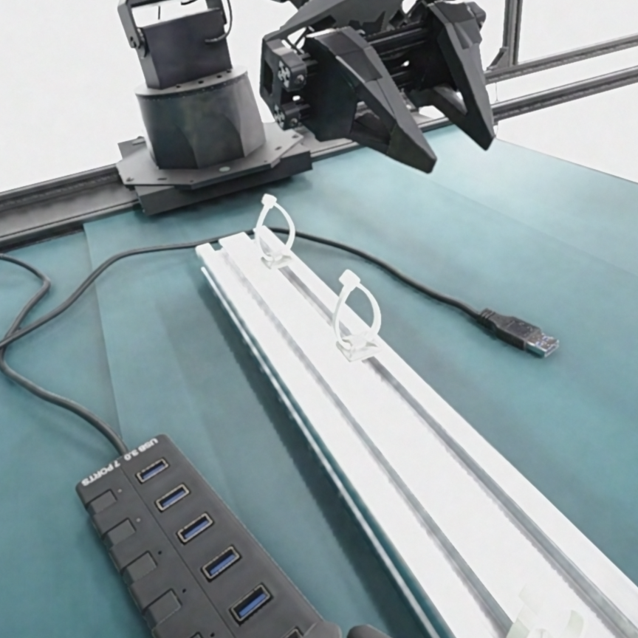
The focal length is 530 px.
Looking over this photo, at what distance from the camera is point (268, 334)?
30.4 centimetres

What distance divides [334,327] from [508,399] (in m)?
0.099

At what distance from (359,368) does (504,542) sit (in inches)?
4.33

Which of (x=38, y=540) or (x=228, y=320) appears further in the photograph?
(x=228, y=320)

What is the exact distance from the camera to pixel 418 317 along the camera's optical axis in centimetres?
35.0

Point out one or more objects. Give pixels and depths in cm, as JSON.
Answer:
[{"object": "black usb cable", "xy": [60, 402], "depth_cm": 29.6}, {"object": "black usb plug", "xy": [511, 334], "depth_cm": 30.9}, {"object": "black usb hub", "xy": [213, 585], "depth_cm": 19.1}]

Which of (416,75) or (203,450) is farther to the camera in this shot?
(416,75)

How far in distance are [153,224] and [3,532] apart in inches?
14.28

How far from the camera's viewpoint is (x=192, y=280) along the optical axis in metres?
0.436

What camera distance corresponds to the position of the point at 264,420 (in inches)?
11.35

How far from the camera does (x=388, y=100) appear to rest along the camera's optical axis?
305 mm

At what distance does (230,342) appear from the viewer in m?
0.355

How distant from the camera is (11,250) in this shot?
0.537 meters

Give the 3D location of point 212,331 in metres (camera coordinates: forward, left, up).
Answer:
(0.368, 0.075, -0.009)

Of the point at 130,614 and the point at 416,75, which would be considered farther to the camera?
the point at 416,75

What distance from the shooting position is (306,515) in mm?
234

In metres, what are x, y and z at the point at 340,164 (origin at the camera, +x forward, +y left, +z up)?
(0.620, -0.024, 0.178)

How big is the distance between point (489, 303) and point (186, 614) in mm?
259
